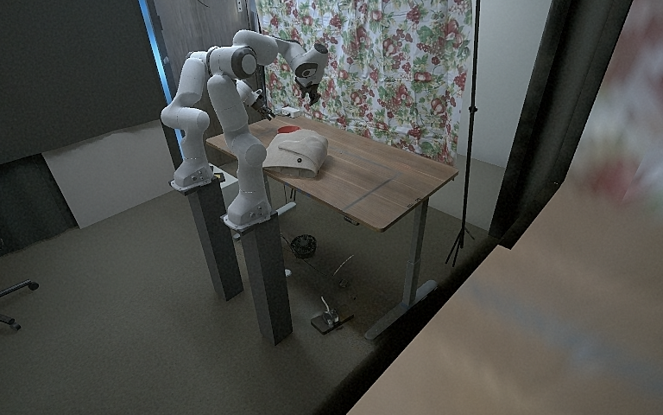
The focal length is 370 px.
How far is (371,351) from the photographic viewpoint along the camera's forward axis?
2.09m

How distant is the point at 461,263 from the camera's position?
2668 mm

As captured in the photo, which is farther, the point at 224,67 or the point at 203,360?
the point at 203,360

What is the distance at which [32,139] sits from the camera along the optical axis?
2630 mm

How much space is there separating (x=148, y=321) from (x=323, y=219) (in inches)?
59.75

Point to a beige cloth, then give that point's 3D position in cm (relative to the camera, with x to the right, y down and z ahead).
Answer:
(293, 149), at (-20.4, -31.7, 198.4)

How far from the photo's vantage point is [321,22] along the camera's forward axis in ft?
7.50

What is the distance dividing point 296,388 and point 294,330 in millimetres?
365

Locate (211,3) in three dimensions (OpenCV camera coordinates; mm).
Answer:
(-1087, -1843, 3296)

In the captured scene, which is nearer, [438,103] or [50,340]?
[438,103]

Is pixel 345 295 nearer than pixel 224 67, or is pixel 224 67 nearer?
pixel 224 67

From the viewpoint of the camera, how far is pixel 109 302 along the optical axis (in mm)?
2442

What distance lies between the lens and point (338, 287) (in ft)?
8.21

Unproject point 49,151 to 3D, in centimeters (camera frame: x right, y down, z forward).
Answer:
(-213.7, -42.2, 276.7)

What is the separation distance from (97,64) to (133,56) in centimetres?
26.3

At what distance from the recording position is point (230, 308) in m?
2.37

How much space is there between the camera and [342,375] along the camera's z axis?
196.9cm

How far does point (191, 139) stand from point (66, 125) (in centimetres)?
162.1
